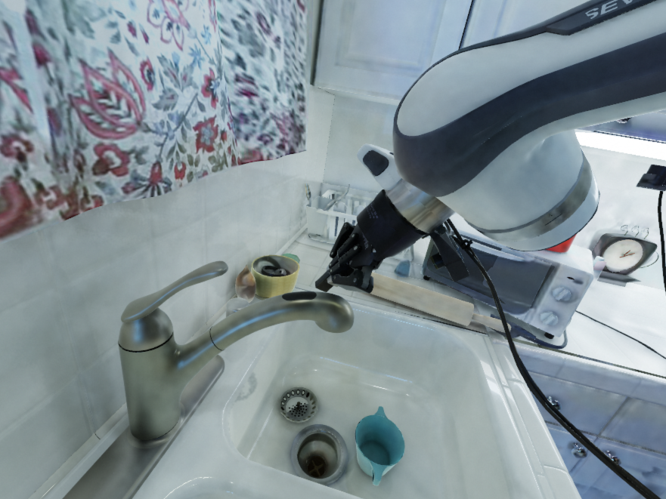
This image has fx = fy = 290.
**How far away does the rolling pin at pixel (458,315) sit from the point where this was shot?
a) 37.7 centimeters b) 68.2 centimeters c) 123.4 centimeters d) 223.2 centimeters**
b

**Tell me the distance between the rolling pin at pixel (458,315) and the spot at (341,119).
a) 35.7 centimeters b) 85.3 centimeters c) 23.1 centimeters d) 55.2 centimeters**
b

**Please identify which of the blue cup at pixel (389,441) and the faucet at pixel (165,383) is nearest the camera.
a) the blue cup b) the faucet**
b

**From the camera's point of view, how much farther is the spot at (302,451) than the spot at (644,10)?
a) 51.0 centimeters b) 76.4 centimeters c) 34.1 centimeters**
a

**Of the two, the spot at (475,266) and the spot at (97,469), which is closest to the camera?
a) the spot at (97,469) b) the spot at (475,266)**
a

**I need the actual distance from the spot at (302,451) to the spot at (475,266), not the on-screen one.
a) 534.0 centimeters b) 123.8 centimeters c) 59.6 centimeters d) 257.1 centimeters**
c

